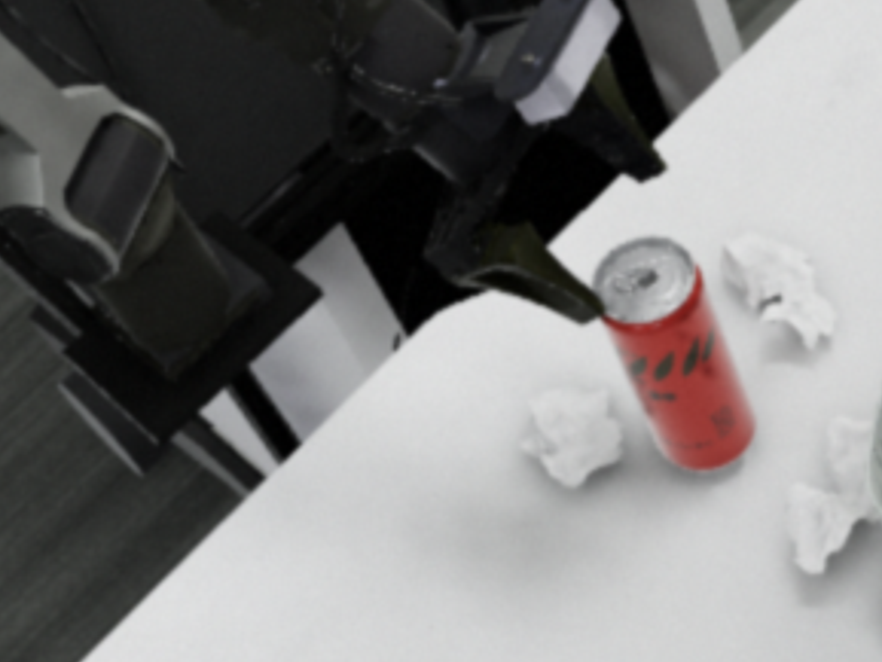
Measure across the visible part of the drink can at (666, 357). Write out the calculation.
Real span ≈ 5.5 cm
Edge pixels: (626, 373), (725, 335)
Span in the image = √((725 - 626)² + (373 - 335)²) = 106 px
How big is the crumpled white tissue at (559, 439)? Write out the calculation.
Real span ≈ 4.9 cm
Edge pixels: (531, 454), (607, 416)
Span in the image = √((607 - 531)² + (454 - 416)²) = 85 px
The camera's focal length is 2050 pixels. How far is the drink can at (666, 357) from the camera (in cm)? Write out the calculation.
Depth = focal length · real span / span in the image = 2050 · 5.5 / 106 = 106.4 cm
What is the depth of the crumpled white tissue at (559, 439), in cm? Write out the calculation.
Depth = focal length · real span / span in the image = 2050 · 4.9 / 85 = 118.2 cm
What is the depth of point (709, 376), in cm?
106.4
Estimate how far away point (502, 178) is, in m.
0.962
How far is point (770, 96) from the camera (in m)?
1.282
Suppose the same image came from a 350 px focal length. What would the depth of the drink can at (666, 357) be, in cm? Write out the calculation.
Depth = focal length · real span / span in the image = 350 · 5.5 / 106 = 18.2 cm
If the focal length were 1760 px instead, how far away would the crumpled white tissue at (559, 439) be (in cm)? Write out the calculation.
Depth = focal length · real span / span in the image = 1760 · 4.9 / 85 = 101.5 cm
